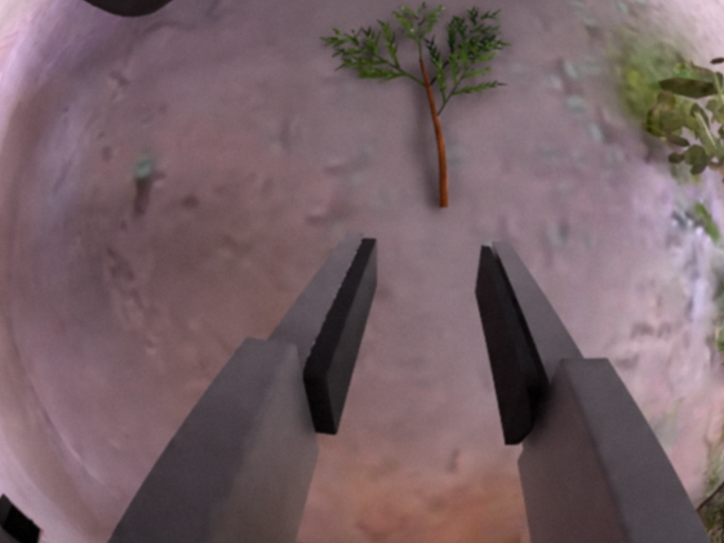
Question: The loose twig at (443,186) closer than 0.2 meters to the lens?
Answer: Yep.

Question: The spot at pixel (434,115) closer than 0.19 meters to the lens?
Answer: Yep.

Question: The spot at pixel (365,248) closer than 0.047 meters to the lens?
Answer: Nope.

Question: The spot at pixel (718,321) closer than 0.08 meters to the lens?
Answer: Nope.

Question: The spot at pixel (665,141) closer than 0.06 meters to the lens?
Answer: Nope.

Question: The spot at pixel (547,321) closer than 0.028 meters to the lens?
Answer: Nope.

